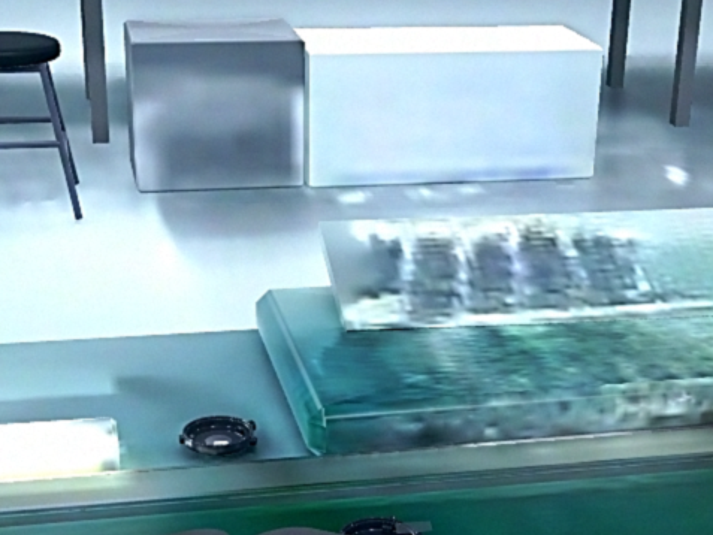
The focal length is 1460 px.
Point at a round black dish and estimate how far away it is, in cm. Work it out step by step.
Pixel: (229, 440)
Endpoints: (179, 435), (254, 435)
Span in pixels = 254 - 179 = 75 px
Real span ~ 4.7 cm
Distance from the camera = focal length * real span / span in pixels = 1460 * 4.7 / 75 = 91.5 cm
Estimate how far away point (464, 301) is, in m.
1.06
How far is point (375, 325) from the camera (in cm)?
102.8
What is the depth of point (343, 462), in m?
0.90
